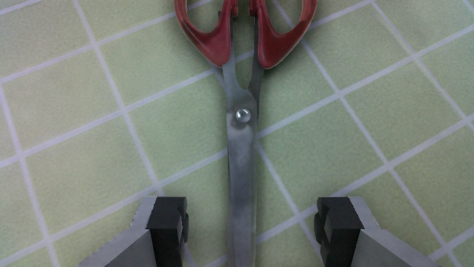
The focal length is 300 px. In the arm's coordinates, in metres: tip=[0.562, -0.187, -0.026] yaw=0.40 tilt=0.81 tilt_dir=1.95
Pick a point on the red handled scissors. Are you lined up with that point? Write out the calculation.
Red handled scissors: at (241, 213)
Where the gripper would land if lowered vertically: (249, 209)
Offset right in the picture ≈ -0.004 m
Offset up in the picture ≈ -0.002 m
Picture right, in the arm's axes = (cos(yaw), sin(yaw)) = (cos(0.40), sin(0.40)) = (0.921, 0.389)
Picture up, in the arm's axes = (-sin(yaw), cos(yaw)) = (-0.389, 0.921)
Move = offset right * picture right + offset up * picture up = -0.004 * (0.921, 0.389) + (-0.002) * (-0.389, 0.921) = (-0.003, -0.003) m
New position = tip + move = (0.562, -0.187) + (-0.003, -0.003) = (0.559, -0.190) m
Distance to move = sqrt((-0.003)^2 + (-0.003)^2) = 0.004 m
Lined up (within 0.02 m)? 0.004 < 0.02, so yes
